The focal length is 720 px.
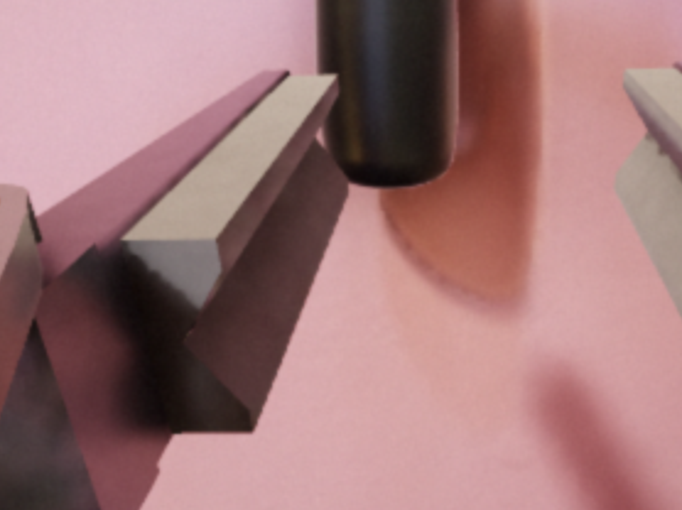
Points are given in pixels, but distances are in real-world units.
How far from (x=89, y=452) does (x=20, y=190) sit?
0.02m

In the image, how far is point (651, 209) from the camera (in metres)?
0.09

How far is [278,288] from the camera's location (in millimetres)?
81

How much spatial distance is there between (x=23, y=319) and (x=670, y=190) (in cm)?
7.9

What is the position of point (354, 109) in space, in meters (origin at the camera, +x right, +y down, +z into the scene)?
(0.003, -0.029, 0.147)

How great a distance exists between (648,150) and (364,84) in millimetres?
60

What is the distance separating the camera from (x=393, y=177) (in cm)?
15.1

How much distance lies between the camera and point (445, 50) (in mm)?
145

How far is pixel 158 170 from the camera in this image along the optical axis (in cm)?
7.2

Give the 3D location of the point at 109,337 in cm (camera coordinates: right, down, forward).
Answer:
(-1.7, 0.6, 5.7)

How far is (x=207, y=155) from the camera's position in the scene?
0.257 ft

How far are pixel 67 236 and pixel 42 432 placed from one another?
1.5cm

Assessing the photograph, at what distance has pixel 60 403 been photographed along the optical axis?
0.167 feet

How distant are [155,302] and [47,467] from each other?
0.01 m

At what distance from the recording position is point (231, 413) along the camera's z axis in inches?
2.57

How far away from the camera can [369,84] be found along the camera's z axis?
0.471 feet

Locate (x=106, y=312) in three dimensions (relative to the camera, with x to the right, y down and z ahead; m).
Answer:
(-0.017, 0.004, 0.057)
